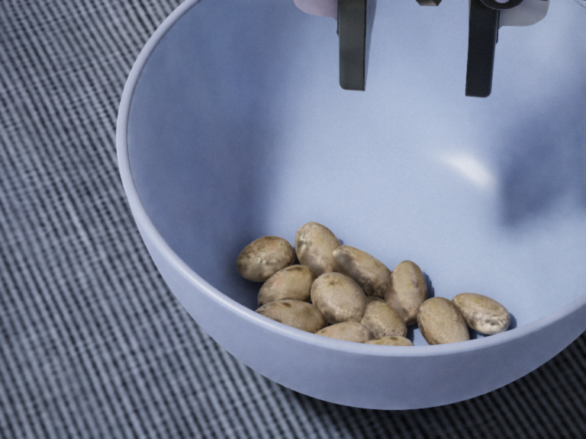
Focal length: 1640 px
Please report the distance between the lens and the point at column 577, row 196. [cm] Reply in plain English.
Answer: About 48.7 cm.
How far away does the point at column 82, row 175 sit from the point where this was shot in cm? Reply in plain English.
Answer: The point at column 82, row 175 sits about 52.6 cm away.
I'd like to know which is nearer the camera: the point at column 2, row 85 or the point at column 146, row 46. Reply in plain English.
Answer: The point at column 146, row 46 is nearer.
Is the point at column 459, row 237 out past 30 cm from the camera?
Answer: Yes.
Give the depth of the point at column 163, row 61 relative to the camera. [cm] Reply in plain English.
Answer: I'd say 46.7 cm.
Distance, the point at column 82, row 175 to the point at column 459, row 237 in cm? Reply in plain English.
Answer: Looks like 12.3 cm.
